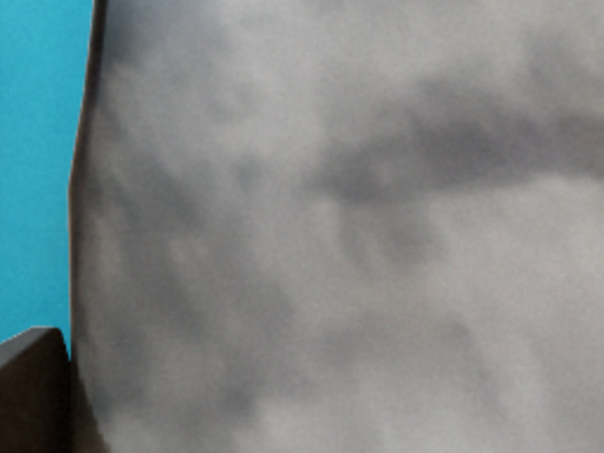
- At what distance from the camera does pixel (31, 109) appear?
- 16.7 cm.
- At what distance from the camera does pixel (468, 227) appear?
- 11.4 cm.
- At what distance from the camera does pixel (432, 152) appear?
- 11.6 cm.
